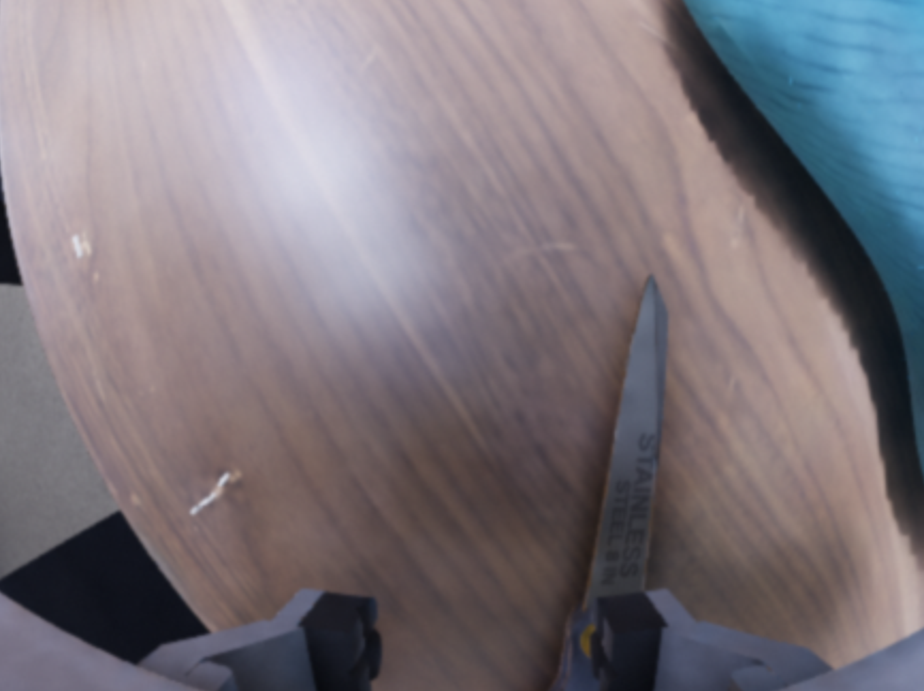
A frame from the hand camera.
To bring the tool in line with pixel (728, 529), nudge it right.
Centering the tool tip on pixel (325, 455) calls for a sideways translation of 0.040 m left.
From the current fingertip position, pixel (543, 197) is reached by moving 0.014 m right, 0.094 m up and 0.023 m forward.
Along the camera's viewing axis, pixel (728, 529) is 0.120 m out.
The gripper's remaining advance to be level with pixel (325, 455) is 0.026 m.
